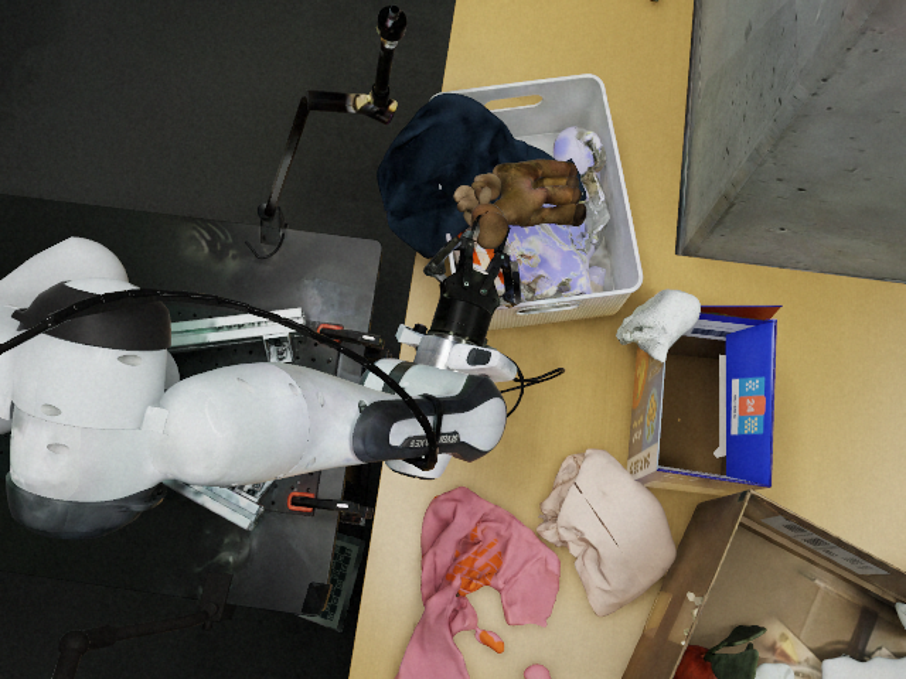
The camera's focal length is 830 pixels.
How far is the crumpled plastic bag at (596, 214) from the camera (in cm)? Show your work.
Actual span ~ 11.9 cm
Opposite edges: (591, 172), (600, 245)
Span in the image = sqrt((600 - 591)**2 + (245 - 172)**2) = 74 px
Depth = focal length * actual span / span in the image = 830 * 11.9 / 74 = 133.5 cm
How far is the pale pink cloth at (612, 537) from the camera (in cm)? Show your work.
Actual span ~ 23.3 cm
Opposite edges: (560, 464), (649, 588)
Span in the image = sqrt((649 - 560)**2 + (588 - 464)**2) = 153 px
Depth = focal length * actual span / span in the image = 830 * 23.3 / 153 = 126.4 cm
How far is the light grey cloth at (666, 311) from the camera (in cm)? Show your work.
Actual span ~ 10.3 cm
Opposite edges: (638, 347), (683, 291)
Span in the image = sqrt((683 - 638)**2 + (347 - 291)**2) = 72 px
Depth = focal length * actual span / span in the image = 830 * 10.3 / 72 = 118.7 cm
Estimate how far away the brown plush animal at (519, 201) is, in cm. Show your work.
Actual span ~ 10.0 cm
Opposite edges: (509, 162), (527, 227)
Span in the image = sqrt((527 - 509)**2 + (227 - 162)**2) = 67 px
Depth = focal length * actual span / span in the image = 830 * 10.0 / 67 = 123.9 cm
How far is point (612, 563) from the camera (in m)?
1.275
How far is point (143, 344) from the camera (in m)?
0.657
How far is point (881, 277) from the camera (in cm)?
144.8
